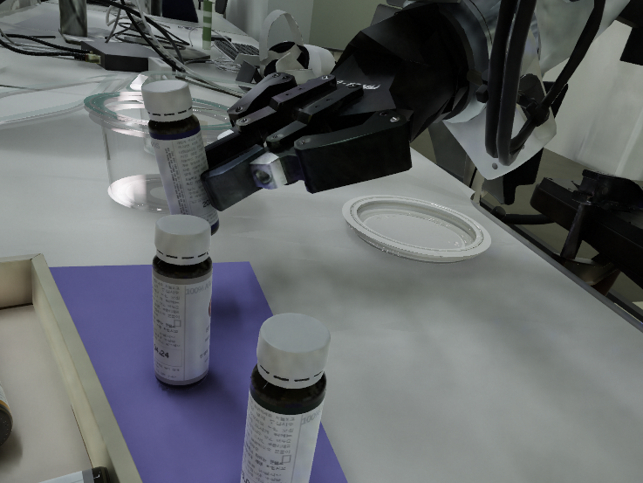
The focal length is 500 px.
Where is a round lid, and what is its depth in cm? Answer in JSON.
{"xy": [397, 216], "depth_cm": 48.7}
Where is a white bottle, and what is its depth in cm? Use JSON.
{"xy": [187, 146], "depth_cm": 24.3}
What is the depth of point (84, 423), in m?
0.19
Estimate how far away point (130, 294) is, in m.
0.29
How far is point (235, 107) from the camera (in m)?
0.30
